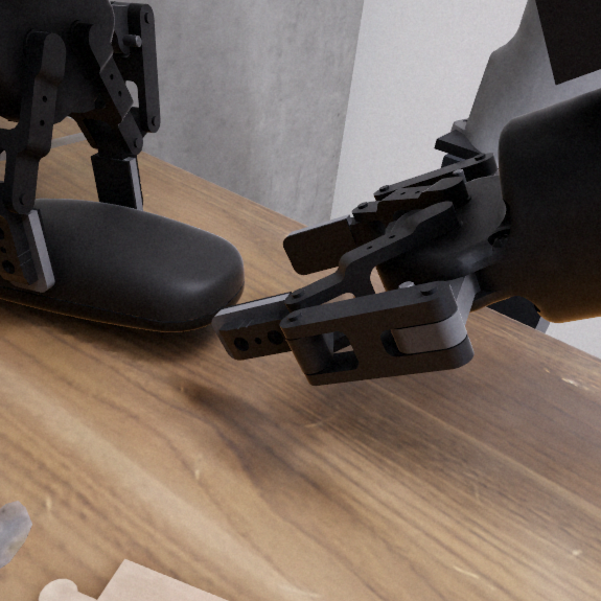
Does the spot at pixel <275, 494> lie beyond 30 centimetres of the camera? Write 1 for yes and 0 for no.
0
distance from camera to the spot at pixel <401, 371>? In cm, please. Leave out the unit.
18.3
Compute the depth of the spot at pixel <136, 213> in camera coordinates. In cm, please. Leave out the unit.
29.2
Which is more close to camera, the spot at pixel <329, 567> or the spot at pixel <553, 491>?
spot at pixel <329, 567>
